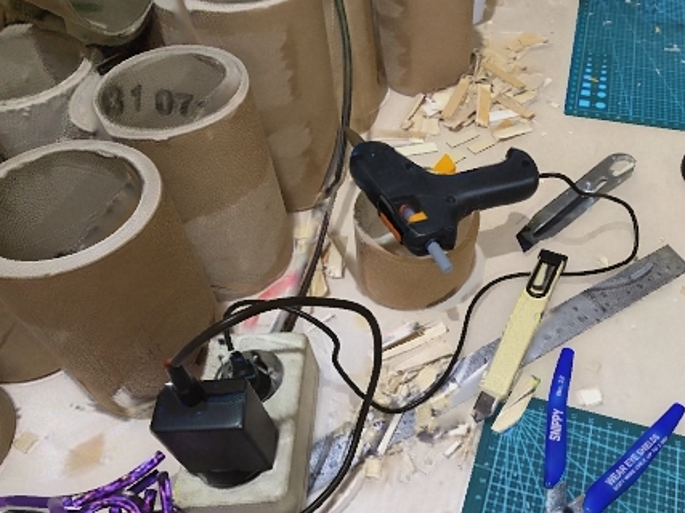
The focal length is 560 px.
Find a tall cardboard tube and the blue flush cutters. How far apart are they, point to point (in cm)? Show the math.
Tall cardboard tube: at (47, 212), depth ≈ 29.4 cm
Blue flush cutters: at (621, 481), depth ≈ 31.1 cm
Difference in the image plane ≈ 34.0 cm
Depth difference = 31.1 − 29.4 = 1.7 cm
Straight-line distance = √(difference in the image plane² + depth difference²) = √(34.0² + 1.7²) = 34.0 cm
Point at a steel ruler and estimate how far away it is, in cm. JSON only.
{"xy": [559, 326], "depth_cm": 38.0}
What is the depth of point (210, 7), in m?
0.324
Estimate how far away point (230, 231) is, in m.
0.352
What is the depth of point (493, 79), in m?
0.546
